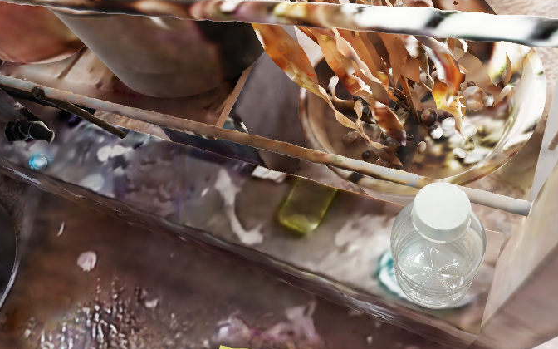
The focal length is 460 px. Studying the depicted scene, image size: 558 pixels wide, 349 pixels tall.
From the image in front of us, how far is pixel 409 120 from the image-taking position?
0.453 metres

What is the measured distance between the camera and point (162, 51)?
0.343 m

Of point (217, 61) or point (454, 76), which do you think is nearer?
point (454, 76)

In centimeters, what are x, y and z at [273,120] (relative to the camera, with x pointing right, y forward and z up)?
(-0.6, 49.9, 5.9)

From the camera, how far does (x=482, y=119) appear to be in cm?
43.5

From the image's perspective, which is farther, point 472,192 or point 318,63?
point 318,63

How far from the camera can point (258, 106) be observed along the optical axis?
457mm

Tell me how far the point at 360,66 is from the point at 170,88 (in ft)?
0.566

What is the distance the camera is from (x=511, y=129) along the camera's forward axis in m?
0.402

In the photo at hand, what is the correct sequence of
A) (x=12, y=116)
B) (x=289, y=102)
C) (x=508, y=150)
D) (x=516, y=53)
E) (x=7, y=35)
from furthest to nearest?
(x=12, y=116), (x=289, y=102), (x=7, y=35), (x=508, y=150), (x=516, y=53)

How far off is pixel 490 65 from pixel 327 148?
0.638 ft

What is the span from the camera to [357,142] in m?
0.461

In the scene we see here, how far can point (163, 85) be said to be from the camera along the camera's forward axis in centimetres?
39.0

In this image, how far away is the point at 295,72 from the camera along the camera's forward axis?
1.151 feet

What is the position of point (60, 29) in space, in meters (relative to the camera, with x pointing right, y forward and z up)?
(-0.212, 0.441, 0.140)

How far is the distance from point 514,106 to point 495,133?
0.091ft

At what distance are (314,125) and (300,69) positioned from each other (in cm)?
11.0
